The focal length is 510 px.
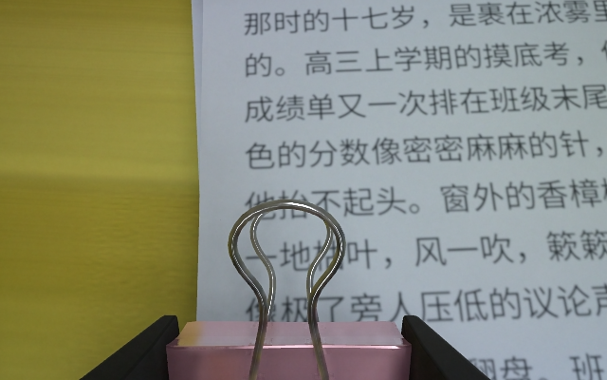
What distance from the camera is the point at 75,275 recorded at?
0.185m

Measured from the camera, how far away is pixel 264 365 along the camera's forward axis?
0.102 m

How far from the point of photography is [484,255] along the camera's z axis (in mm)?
183

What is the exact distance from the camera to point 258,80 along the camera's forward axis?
20.4cm

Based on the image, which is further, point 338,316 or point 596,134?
point 596,134

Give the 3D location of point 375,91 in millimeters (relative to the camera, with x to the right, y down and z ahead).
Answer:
(28, -39, 202)

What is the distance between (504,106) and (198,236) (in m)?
0.128

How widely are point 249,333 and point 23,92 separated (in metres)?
0.159

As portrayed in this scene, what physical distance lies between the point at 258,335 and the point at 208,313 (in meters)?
0.084

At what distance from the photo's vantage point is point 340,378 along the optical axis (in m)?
0.104

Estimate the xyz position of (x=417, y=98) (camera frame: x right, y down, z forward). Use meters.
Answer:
(0.045, -0.036, 0.201)

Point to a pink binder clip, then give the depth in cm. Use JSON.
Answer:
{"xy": [256, 351], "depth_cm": 9.9}

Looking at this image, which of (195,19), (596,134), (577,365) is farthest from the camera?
(195,19)

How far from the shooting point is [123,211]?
19.3 centimetres

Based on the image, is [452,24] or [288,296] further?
[452,24]

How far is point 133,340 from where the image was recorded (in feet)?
0.311

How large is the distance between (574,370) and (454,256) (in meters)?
0.053

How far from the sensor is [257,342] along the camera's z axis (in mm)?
98
